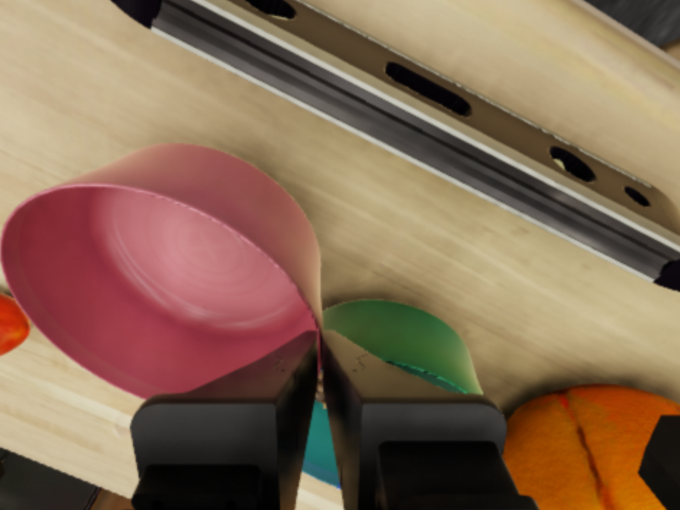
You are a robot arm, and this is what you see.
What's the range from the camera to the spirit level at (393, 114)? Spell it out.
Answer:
Five inches.
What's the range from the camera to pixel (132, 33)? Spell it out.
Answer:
Seven inches.
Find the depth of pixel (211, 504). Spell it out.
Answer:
Four inches.
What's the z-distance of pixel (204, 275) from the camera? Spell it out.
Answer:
Eight inches.
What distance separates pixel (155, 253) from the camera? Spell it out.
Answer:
Eight inches.
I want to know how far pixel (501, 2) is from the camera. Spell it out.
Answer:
Six inches.
